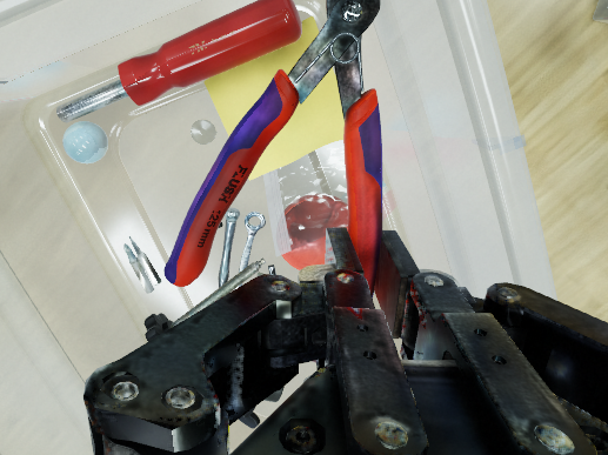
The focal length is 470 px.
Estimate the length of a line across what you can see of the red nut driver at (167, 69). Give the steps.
Real span ≈ 15.9 cm
Endpoints: (60, 118), (298, 11)
Apparent span = √((298 - 60)² + (118 - 11)²) = 261 px
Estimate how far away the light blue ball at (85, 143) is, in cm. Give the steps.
Real span ≈ 2.6 cm
Endpoints: (85, 121), (85, 163)
Apparent span = 163 - 121 = 42 px
Distance = focal length · real span / apparent span = 470 · 2.6 / 42 = 29.1 cm
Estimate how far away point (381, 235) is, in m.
0.162
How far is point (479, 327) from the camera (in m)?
0.101
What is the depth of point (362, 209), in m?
0.156
